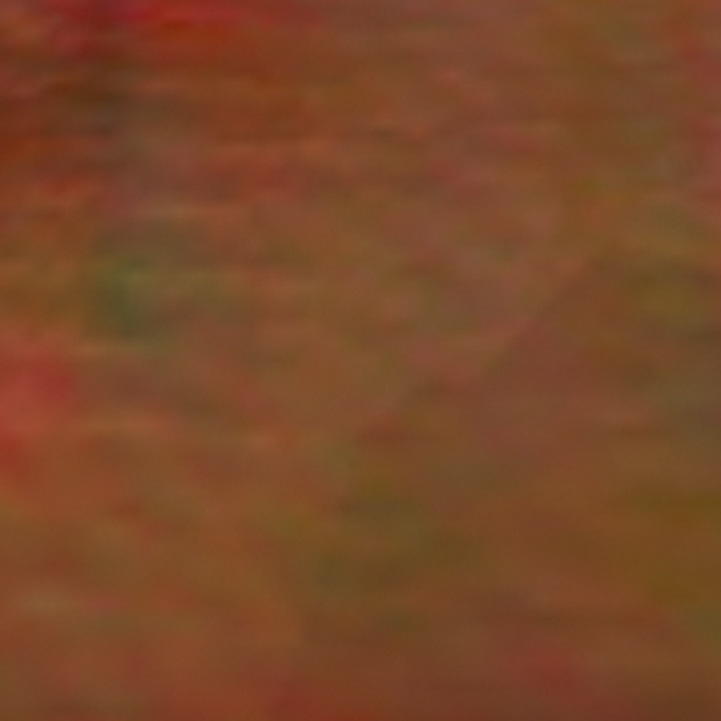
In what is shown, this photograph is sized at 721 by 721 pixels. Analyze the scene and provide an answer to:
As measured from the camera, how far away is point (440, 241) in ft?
0.15

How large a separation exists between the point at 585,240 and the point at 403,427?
1.4 centimetres

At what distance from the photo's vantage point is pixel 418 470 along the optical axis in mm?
43

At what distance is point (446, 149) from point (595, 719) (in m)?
0.03

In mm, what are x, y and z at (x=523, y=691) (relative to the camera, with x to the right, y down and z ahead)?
(7, 14, 39)

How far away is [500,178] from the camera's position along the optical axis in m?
0.05

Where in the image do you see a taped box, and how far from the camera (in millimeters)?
(603, 407), 43 millimeters

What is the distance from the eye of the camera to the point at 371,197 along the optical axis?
49 millimetres

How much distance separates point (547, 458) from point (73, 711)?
0.02 meters

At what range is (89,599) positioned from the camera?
4.3 centimetres

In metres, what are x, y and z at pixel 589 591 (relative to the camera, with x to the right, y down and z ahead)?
(0.011, 0.010, 0.040)

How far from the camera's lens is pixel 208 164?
5.1 cm

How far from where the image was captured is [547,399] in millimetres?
44

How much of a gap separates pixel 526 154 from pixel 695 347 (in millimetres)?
15

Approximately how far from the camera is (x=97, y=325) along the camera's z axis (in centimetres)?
4.8
